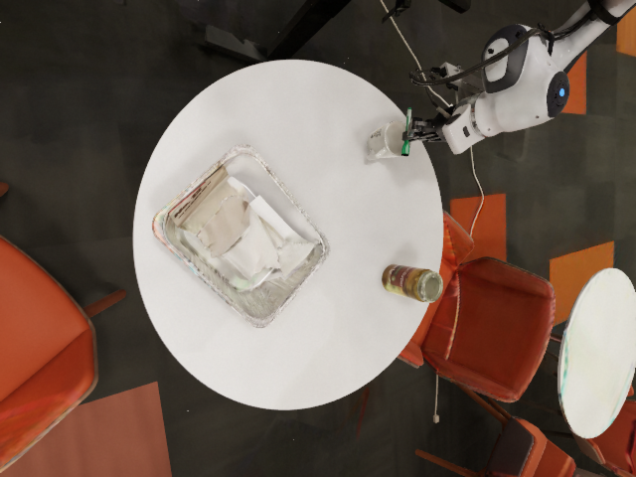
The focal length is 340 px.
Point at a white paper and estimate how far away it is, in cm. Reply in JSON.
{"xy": [262, 250], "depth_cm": 78.0}
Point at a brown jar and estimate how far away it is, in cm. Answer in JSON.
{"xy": [395, 273], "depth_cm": 96.2}
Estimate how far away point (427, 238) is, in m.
1.097
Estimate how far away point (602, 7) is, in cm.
55.0
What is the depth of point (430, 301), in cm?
89.1
